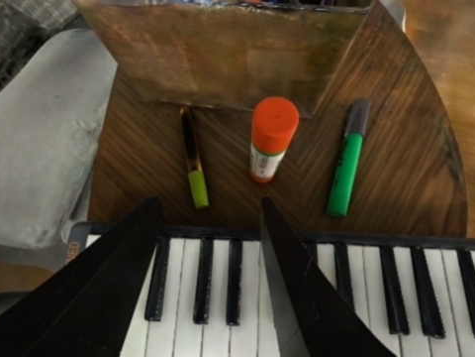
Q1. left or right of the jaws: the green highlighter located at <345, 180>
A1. Right

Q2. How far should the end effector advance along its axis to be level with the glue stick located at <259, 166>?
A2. 0.060 m

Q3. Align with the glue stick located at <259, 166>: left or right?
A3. Right

